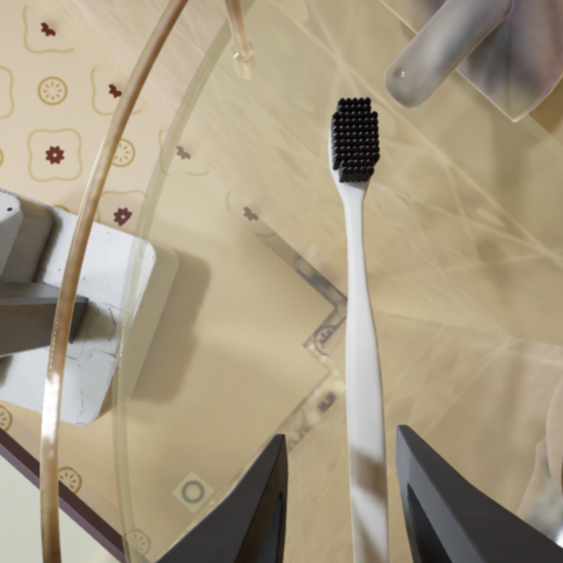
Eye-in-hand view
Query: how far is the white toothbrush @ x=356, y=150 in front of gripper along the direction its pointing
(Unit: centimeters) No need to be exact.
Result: 4 cm along the approach axis.
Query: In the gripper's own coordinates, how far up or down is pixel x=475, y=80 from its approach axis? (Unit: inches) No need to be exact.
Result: You'd move 4 in up.
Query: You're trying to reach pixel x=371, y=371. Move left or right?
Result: right
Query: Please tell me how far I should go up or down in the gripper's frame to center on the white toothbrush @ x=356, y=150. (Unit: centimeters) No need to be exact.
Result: It's 8 cm up in the gripper's frame.
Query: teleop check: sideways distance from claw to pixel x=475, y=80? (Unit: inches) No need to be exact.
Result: I'd say 2 in to the right.
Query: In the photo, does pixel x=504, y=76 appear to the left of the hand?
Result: no
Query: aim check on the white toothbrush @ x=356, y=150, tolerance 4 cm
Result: no
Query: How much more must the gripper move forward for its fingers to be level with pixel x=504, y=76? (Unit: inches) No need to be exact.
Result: Pixel x=504, y=76: 2 in.
